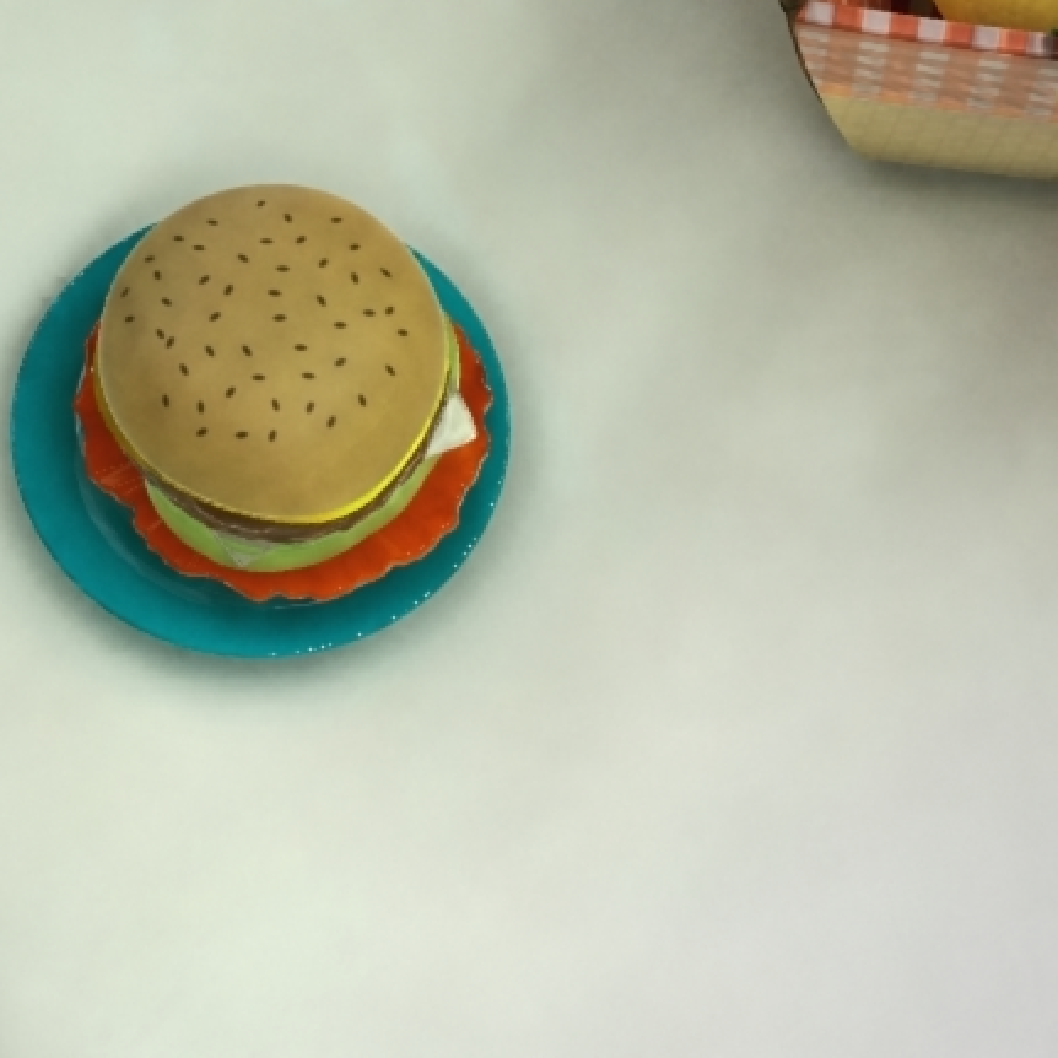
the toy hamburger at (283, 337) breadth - 6.5 cm
